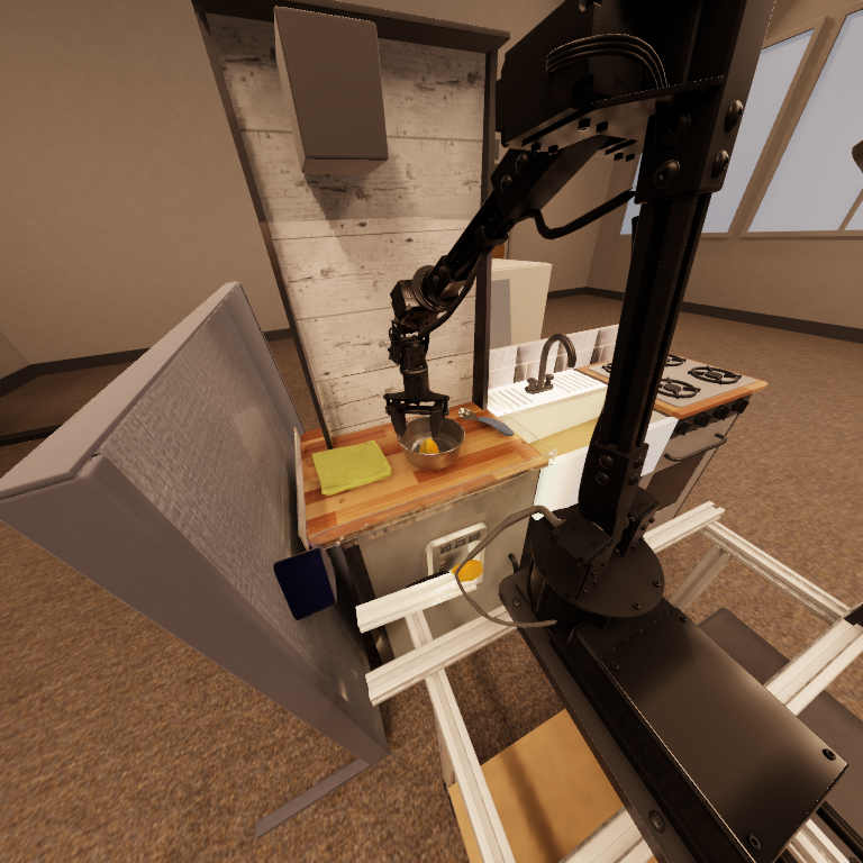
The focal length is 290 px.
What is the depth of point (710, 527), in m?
0.401
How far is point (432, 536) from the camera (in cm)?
49.6
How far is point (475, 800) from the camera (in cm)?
22.2
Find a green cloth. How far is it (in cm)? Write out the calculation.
Position in the image: (363, 460)
Opposite edges: (318, 475), (385, 457)
Size in pixels = √((385 - 318)² + (475 - 457)²) = 69 px
Actual size ≈ 11.2 cm
Depth = focal length × actual size / size in pixels = 290 × 11.2 / 69 = 47.1 cm
